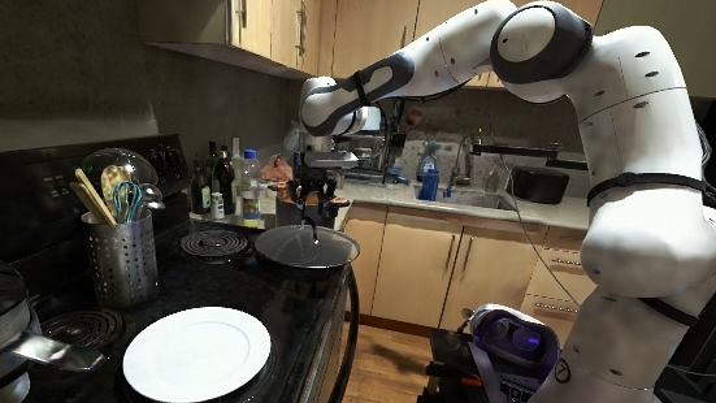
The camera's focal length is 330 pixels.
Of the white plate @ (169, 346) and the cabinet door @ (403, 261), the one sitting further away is the cabinet door.
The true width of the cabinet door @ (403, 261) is 393 millimetres.
